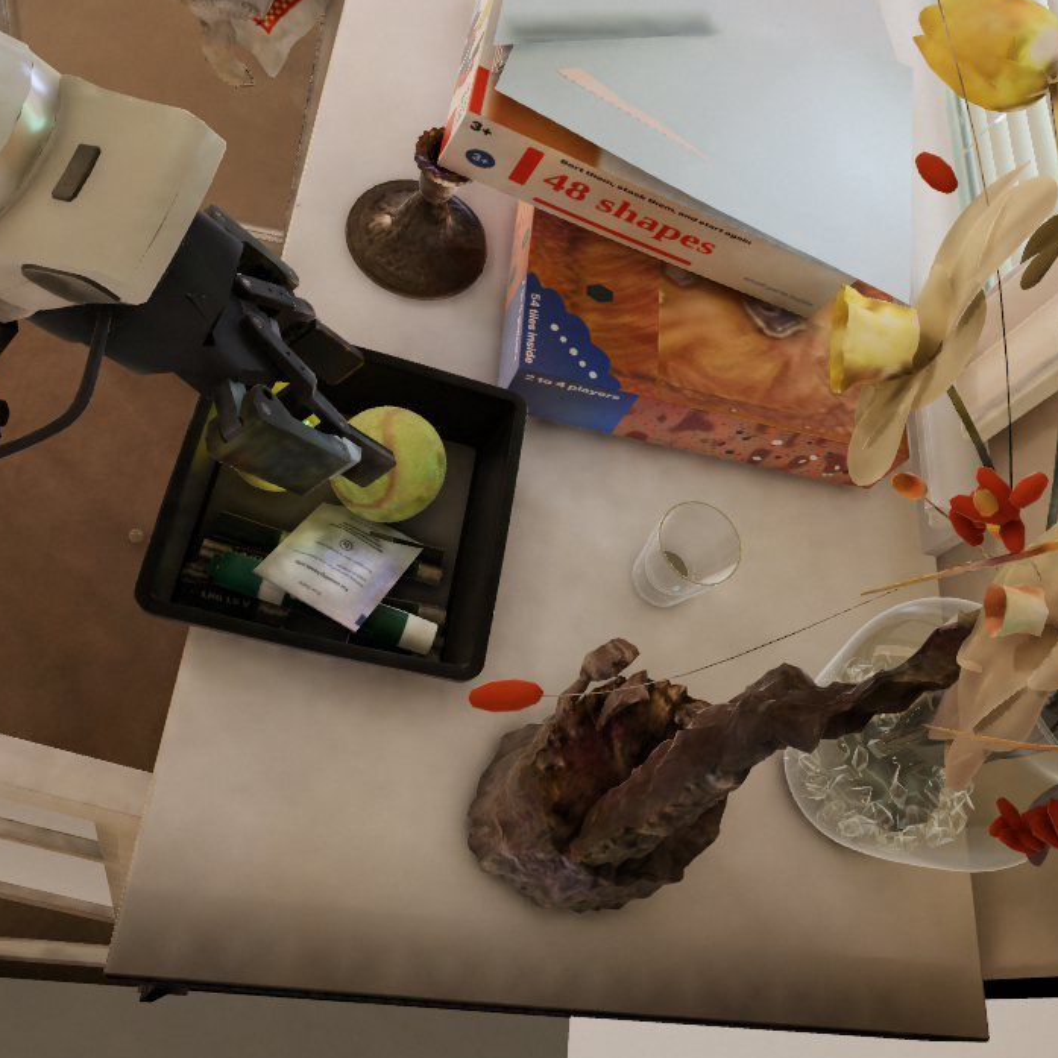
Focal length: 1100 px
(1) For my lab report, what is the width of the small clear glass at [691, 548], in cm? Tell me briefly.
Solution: Something like 4.9 centimeters.
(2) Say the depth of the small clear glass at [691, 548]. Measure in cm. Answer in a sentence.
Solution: I'd estimate 66.0 centimeters.
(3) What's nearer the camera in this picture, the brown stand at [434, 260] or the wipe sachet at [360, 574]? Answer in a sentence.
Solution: The wipe sachet is in front.
